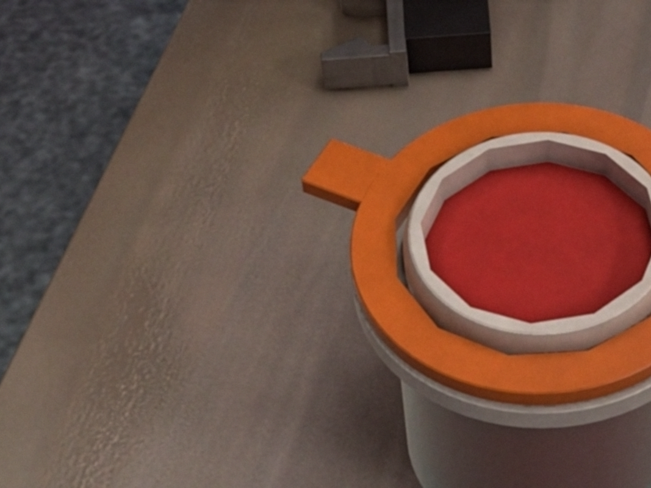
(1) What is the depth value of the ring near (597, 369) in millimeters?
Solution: 363 millimeters
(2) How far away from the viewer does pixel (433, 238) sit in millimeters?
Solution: 388 millimeters
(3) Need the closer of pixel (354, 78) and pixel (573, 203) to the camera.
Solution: Pixel (573, 203)
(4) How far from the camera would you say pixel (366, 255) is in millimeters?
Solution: 384 millimeters
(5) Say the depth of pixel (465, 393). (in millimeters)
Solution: 367 millimeters
